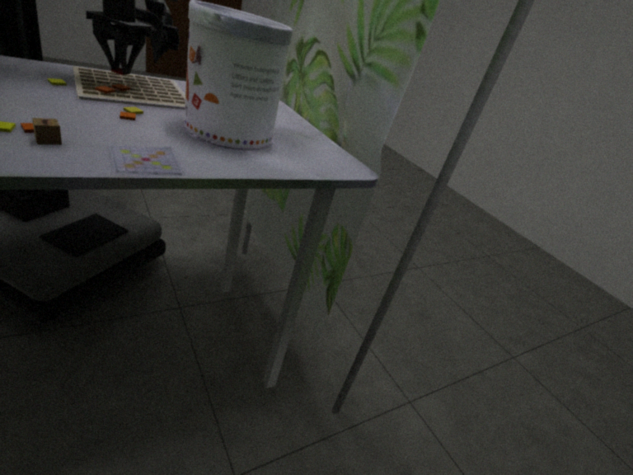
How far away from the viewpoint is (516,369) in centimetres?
149.4

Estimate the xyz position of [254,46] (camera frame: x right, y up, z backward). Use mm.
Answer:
(-102, 313, -614)

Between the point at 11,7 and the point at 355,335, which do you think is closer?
the point at 11,7

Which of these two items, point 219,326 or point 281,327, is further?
point 219,326

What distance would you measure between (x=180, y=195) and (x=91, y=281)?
877 millimetres

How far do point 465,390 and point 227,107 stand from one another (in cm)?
123.7

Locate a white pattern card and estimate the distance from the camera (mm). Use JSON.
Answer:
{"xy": [130, 158], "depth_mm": 567}

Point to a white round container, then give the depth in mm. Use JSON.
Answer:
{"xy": [218, 89], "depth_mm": 643}

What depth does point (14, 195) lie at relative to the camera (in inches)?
45.44

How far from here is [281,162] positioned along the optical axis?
0.71 m

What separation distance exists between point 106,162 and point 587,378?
188.5cm

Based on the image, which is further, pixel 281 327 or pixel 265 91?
pixel 281 327

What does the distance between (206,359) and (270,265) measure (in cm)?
56.5

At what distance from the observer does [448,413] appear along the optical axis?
1236 mm

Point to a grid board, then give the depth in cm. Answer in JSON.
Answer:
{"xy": [145, 91], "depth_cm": 85.1}

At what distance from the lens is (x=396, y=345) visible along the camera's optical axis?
1440 millimetres

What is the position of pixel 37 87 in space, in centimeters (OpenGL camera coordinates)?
(-53.3, 28.6, -71.6)

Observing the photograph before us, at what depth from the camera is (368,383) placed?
125.7cm

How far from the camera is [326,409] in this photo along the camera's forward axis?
113.6cm

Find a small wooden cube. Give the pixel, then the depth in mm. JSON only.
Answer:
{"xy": [45, 133], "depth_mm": 531}

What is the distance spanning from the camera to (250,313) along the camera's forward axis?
138.7cm
